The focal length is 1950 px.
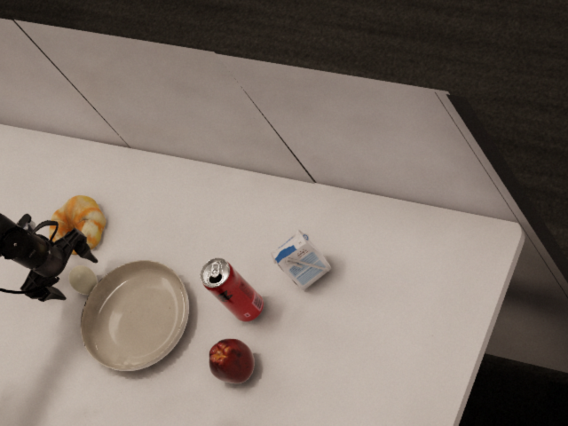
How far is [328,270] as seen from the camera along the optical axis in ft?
10.887

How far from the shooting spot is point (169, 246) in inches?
137.23

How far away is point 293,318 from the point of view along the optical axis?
3316mm

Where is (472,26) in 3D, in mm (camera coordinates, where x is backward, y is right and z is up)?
(-4375, 422, 418)

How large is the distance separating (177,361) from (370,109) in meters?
0.626

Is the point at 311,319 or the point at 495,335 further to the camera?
the point at 495,335

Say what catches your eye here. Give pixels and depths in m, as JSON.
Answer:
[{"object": "red soda can", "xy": [240, 303], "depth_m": 3.288}, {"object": "dark red fruit", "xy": [237, 360], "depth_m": 3.248}, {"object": "egg", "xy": [81, 283], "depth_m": 3.473}, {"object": "beige plate", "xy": [134, 319], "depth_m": 3.438}]

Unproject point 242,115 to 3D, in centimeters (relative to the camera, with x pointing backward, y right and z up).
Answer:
(-325.7, -6.9, 16.2)

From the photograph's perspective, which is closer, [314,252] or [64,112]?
[314,252]

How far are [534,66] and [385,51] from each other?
1.194 ft

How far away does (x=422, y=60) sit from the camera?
438.5 cm

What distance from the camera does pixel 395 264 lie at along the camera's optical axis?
10.777 ft

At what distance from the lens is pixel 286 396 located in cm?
325.2

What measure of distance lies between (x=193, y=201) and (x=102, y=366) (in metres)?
0.338

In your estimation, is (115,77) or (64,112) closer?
(115,77)

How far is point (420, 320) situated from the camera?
321.7 centimetres

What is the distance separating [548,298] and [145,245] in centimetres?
73.1

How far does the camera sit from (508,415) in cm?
391.2
